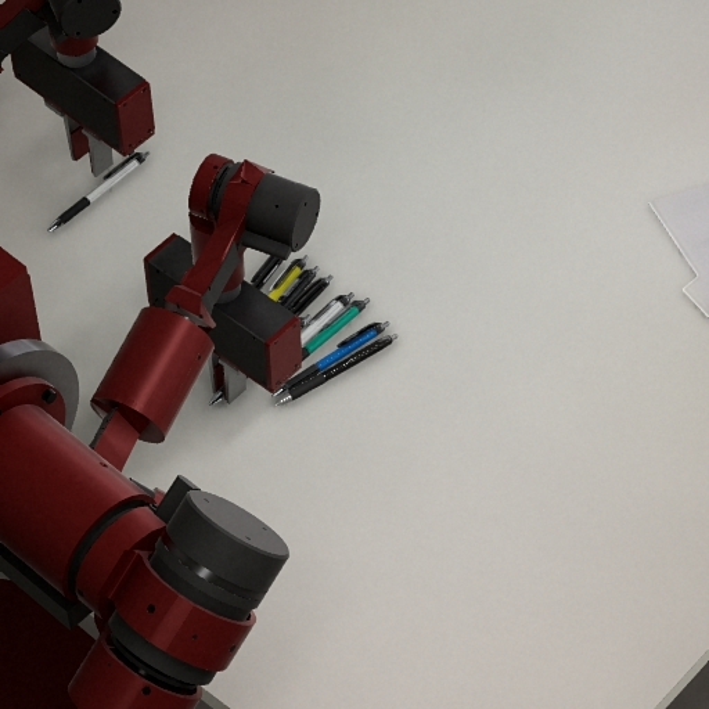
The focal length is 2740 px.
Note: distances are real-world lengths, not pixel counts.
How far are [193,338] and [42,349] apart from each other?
35.5 cm

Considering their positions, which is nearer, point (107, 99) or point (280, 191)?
point (280, 191)

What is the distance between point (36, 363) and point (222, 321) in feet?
1.804

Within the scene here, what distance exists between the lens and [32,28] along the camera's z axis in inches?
99.77

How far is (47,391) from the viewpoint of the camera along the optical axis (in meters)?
1.997

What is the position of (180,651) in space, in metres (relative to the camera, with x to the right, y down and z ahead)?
(-0.119, 0.204, 1.878)

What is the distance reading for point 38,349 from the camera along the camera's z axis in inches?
77.94

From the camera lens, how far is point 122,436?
2.303 meters

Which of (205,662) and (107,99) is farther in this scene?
(107,99)

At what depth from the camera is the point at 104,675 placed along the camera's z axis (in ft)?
6.221

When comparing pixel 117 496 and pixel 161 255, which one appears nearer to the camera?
pixel 117 496

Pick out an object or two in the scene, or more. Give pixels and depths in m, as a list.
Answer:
- black click pen [285, 301]: 2.716 m
- white click pen [323, 313]: 2.703 m
- yellow click pen [299, 263]: 2.746 m
- blue click pen [303, 377]: 2.659 m

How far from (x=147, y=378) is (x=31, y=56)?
0.508 meters

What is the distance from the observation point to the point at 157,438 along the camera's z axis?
91.74 inches

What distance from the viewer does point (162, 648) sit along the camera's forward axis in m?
1.878

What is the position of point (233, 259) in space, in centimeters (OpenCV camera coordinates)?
(-10.6, -8.3, 238.7)

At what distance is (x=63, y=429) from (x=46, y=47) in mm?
769

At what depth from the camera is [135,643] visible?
6.192 ft
